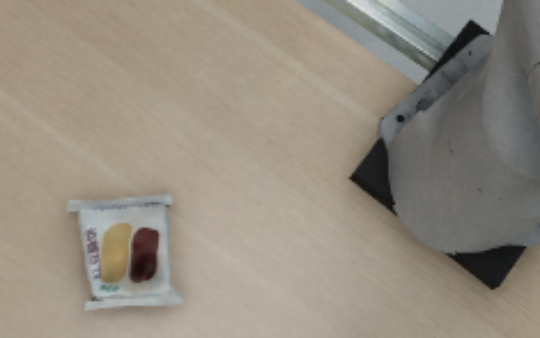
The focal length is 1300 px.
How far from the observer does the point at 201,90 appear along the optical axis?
1229 millimetres

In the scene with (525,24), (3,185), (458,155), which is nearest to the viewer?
(525,24)

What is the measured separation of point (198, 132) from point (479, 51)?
28.5 cm

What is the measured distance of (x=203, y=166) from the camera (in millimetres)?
1210

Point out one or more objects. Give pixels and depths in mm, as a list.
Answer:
- white packaged snack cake (132, 228): 1150 mm

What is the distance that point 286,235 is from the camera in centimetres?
120.6

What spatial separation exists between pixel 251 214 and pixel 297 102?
0.396 ft

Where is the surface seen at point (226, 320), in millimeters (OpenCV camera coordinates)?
(-39, 136, 1176)

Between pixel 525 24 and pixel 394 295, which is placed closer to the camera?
pixel 525 24

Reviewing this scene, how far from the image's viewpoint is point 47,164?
118.4 centimetres

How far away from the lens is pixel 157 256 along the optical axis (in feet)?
3.769

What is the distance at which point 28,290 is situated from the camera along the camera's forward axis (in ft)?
3.779

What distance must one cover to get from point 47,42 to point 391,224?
0.366 meters

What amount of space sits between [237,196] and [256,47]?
15.0cm

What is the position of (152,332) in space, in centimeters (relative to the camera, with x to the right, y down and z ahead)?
(-10.4, 14.5, 116.1)

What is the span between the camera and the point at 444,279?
1.222m

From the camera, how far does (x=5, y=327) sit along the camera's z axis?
1140 mm

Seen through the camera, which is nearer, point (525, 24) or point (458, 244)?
point (525, 24)
